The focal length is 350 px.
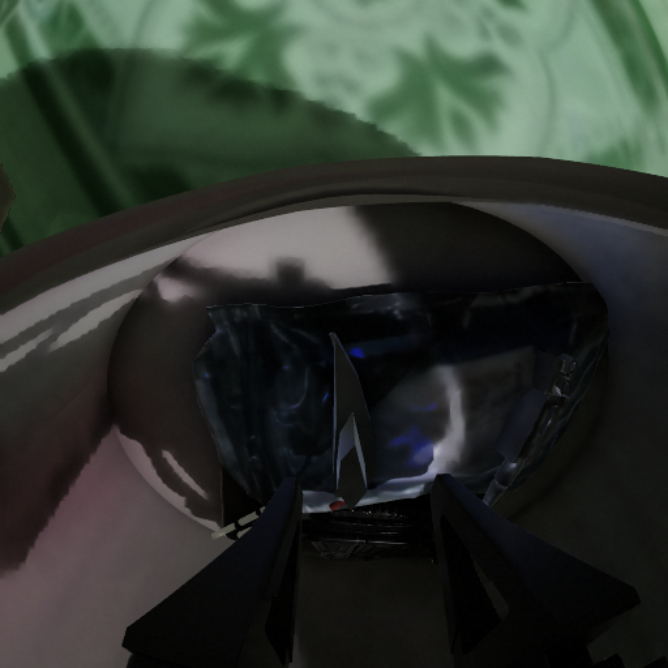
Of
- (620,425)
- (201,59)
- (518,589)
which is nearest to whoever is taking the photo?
(518,589)

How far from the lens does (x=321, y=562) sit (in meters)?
0.21

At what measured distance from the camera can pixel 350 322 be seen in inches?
4.25

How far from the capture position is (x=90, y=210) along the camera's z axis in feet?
0.35

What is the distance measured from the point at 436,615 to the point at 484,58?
11.20 inches

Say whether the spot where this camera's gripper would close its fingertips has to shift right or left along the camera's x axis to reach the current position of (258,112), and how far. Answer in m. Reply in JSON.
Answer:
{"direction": "left", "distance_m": 0.036}

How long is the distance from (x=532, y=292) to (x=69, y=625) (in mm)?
230

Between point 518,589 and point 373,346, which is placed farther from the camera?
point 373,346

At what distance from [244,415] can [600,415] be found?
17.5 centimetres

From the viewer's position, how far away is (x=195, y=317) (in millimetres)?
116

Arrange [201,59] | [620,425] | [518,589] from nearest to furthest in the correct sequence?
1. [518,589]
2. [201,59]
3. [620,425]

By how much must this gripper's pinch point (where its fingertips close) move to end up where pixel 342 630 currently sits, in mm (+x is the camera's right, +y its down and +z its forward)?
(-7, 133, 51)

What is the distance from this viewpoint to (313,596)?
7.20 inches

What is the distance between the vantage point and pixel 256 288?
11.1 cm

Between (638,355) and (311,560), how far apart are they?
0.751 feet

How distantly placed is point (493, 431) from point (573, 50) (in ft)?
0.50

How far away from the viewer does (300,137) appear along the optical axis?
10.0cm

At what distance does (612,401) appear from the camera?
0.13 metres

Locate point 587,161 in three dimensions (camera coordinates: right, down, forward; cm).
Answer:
(9.9, -6.8, 9.8)

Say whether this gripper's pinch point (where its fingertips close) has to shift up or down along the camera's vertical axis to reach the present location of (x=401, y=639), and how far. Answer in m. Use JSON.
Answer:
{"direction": "down", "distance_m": 0.136}

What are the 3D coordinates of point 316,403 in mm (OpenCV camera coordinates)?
(-6, 25, 122)

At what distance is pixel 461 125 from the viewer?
0.10 m

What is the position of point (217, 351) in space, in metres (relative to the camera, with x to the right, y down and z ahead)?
(-0.040, 0.006, 0.115)

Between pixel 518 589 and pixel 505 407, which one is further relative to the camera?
pixel 505 407

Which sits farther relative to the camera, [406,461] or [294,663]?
[294,663]

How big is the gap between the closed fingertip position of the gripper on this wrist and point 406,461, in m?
0.02

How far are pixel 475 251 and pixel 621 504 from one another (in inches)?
5.96
